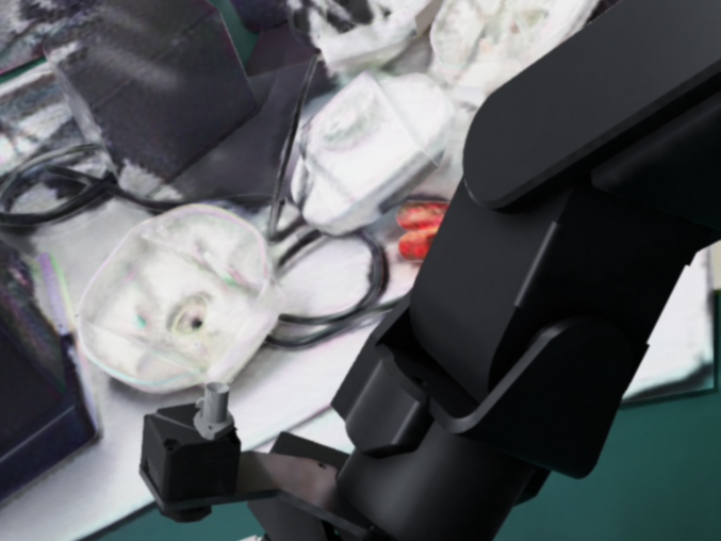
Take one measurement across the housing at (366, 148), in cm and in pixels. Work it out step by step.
Physical size ≈ 10.4 cm
Opposite edges: (298, 209), (438, 86)
Apparent size = √((438 - 298)² + (209 - 86)²) = 186 px
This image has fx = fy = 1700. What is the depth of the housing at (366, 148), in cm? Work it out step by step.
Distance from the camera = focal length · physical size / apparent size = 1700 · 10.4 / 186 = 95.1 cm
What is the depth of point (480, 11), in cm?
103.5
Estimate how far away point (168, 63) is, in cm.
103.0
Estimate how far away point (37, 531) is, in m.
0.831
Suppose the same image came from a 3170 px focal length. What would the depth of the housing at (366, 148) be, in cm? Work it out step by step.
Distance from the camera = focal length · physical size / apparent size = 3170 · 10.4 / 186 = 177.2 cm
